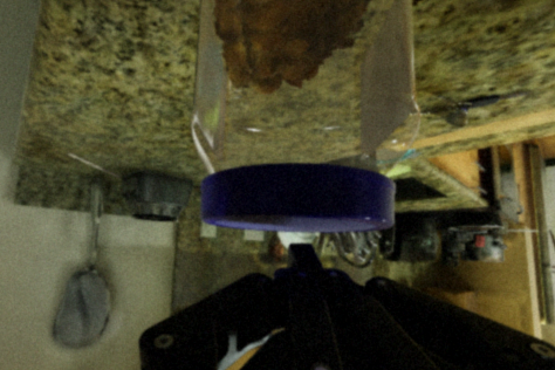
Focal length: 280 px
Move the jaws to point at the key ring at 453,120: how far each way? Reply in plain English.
Move 24.1 centimetres to the right and 8.9 centimetres up.

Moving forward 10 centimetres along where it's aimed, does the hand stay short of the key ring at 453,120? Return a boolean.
true

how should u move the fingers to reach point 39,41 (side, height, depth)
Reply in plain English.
23.7 centimetres to the left, 15.9 centimetres up and 15.2 centimetres forward to get there.

